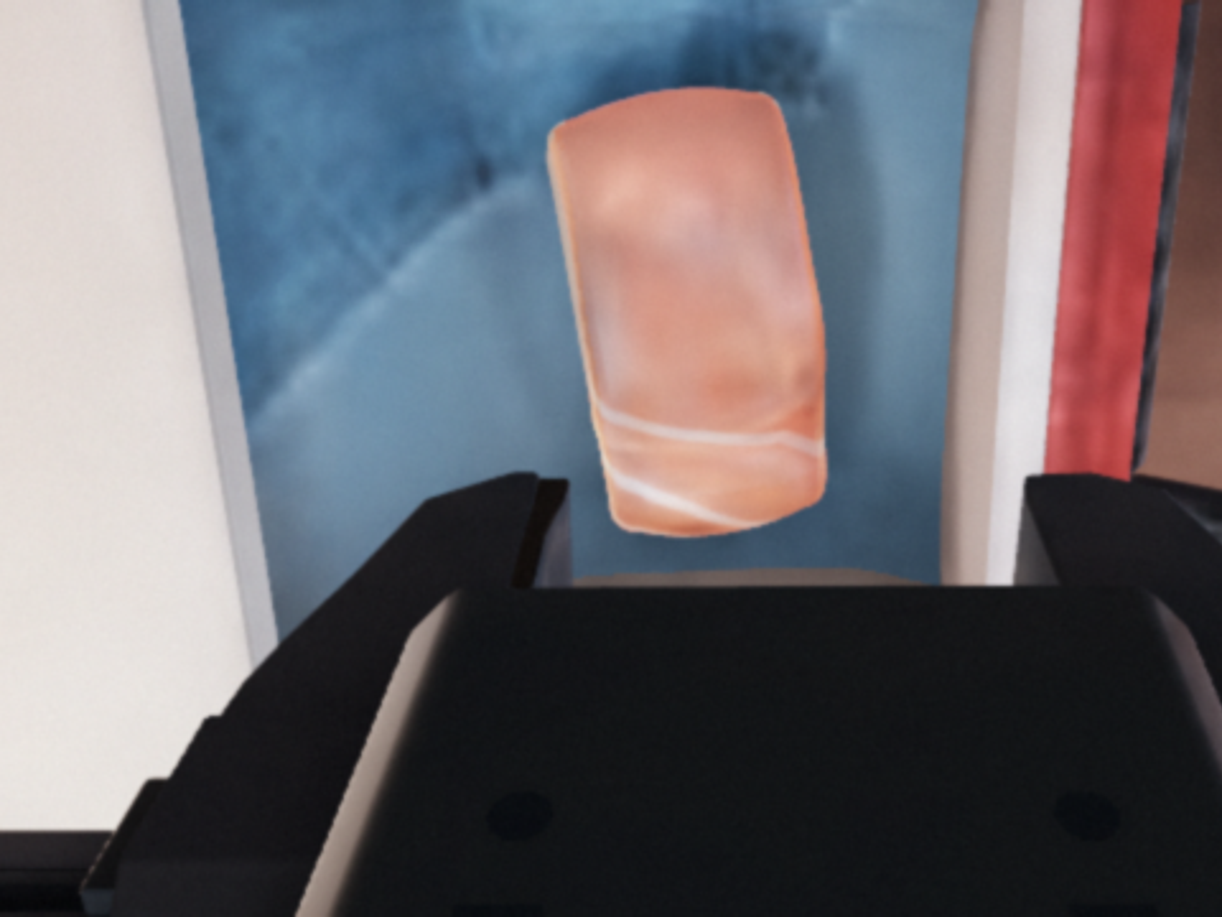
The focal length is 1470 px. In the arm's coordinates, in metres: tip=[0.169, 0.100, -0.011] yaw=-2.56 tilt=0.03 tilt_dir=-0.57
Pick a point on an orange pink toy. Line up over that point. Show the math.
Orange pink toy: pixel (658, 368)
Where the gripper would land: (794, 340)
Error right in the image ≈ -0.016 m
Error up in the image ≈ -0.002 m
Image right, in the arm's axes = (cos(yaw), sin(yaw)) = (cos(-2.56), sin(-2.56)) = (-0.836, -0.549)
Image up, in the arm's axes = (-sin(yaw), cos(yaw)) = (0.549, -0.836)
Move = error right × image right + error up × image up = -0.016 × (-0.836, -0.549) + (-0.002) × (0.549, -0.836) = (0.012, 0.010) m
New position = tip + move = (0.169, 0.100) + (0.012, 0.010) = (0.181, 0.110) m
Distance to move = √(0.012² + 0.010²) = 0.016 m
Lined up to begin with (within 0.02 m)? 0.016 < 0.02, so yes
